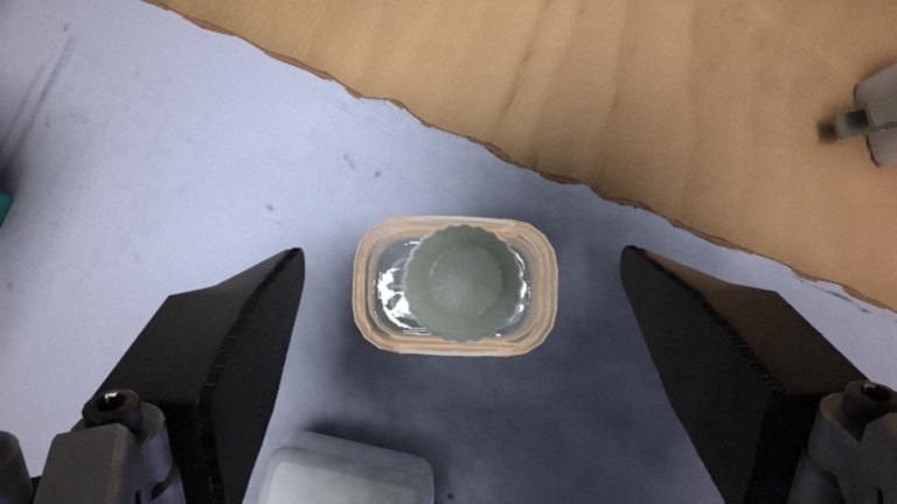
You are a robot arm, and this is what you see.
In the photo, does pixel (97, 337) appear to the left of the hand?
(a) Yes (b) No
(a)
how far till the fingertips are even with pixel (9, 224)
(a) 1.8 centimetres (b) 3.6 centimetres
(b)
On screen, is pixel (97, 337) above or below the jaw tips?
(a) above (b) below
(b)
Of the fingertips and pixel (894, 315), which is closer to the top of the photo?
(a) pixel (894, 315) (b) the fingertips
(b)
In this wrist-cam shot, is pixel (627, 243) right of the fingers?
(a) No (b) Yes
(b)
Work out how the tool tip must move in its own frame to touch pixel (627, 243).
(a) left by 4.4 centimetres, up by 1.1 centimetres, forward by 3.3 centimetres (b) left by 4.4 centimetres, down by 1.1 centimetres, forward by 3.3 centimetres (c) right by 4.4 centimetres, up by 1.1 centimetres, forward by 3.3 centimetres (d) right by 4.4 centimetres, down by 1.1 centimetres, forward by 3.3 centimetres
(d)
